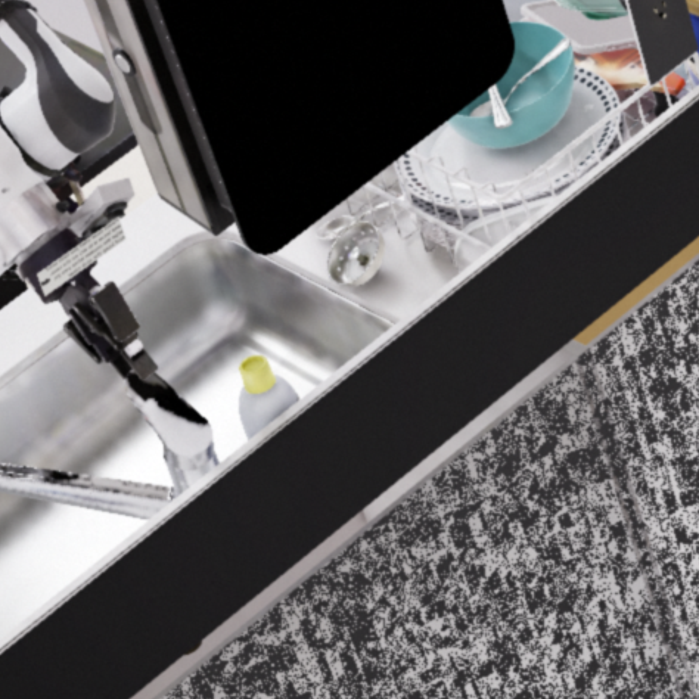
The chrome faucet @ (68,488) has a depth from the camera of 14.7 ft.
Straight-line distance, point (605,223) to the chrome faucet @ (68,488): 2.2 ft.
The range from the camera to point (515,67) is 16.0 ft.
By my estimate, point (204,211) is 14.3 ft from the camera.
Going straight from point (578,698) to point (204,211) covers 2.9 ft.
From where the picture was taken, point (696,636) is about 16.4 ft away.
